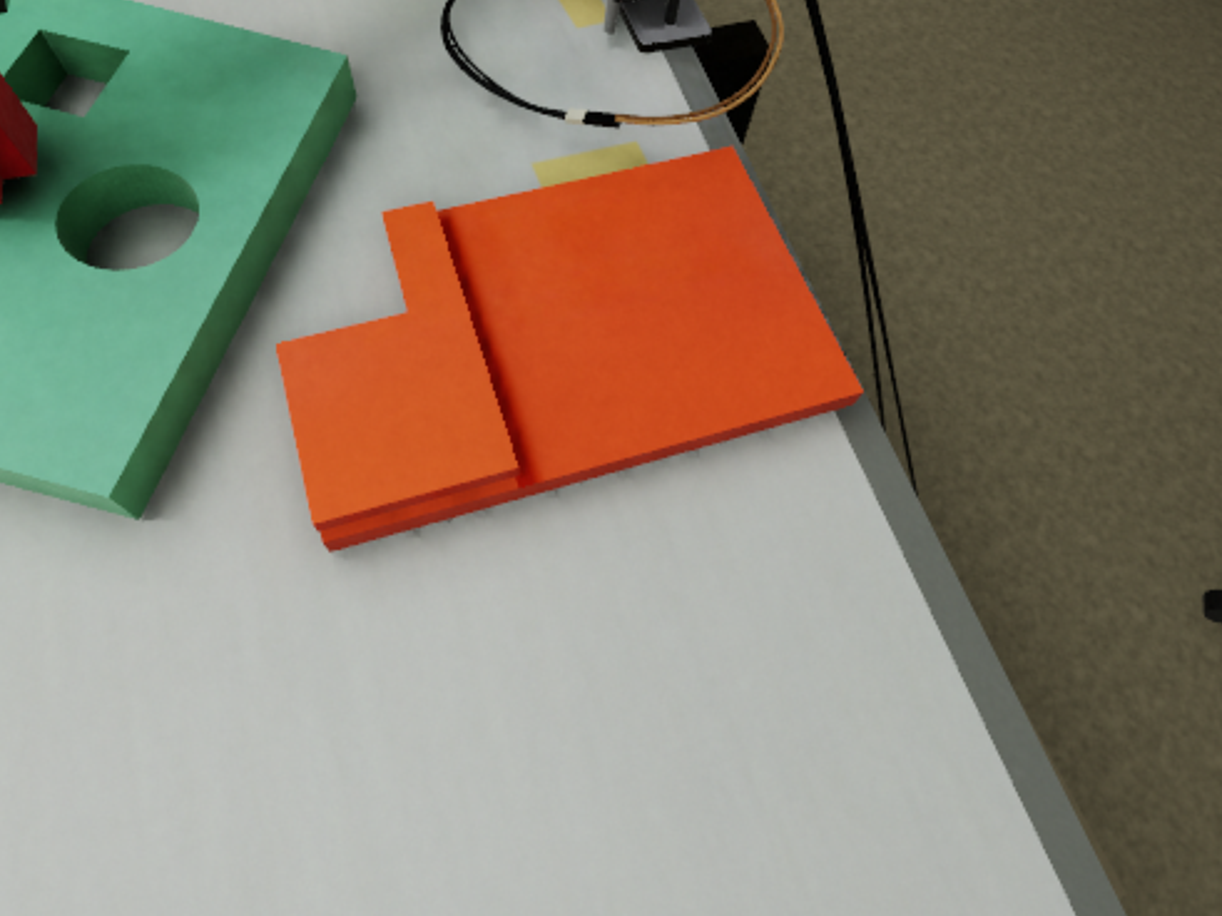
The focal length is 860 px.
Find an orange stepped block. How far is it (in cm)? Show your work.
Pixel: (528, 337)
Endpoints: (286, 402), (793, 259)
Apparent span = sqrt((793 - 286)^2 + (402 - 259)^2) = 527 px
Real span: about 17.2 cm
Distance from the camera = focal length * real span / apparent span = 860 * 17.2 / 527 = 28.1 cm
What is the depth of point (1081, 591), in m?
1.039
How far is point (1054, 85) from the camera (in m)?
1.420
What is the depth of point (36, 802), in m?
0.218
